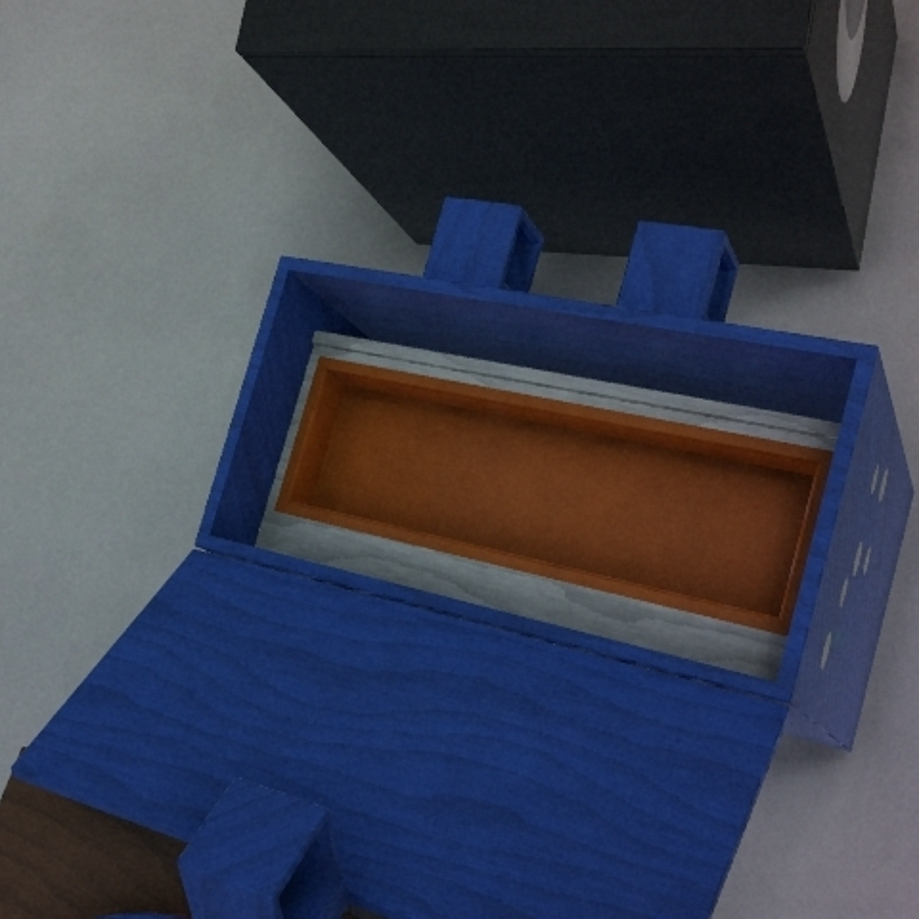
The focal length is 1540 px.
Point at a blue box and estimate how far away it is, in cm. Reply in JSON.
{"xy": [439, 667], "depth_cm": 23.5}
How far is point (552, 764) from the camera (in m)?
0.217
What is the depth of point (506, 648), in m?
0.236
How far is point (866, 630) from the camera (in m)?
0.284
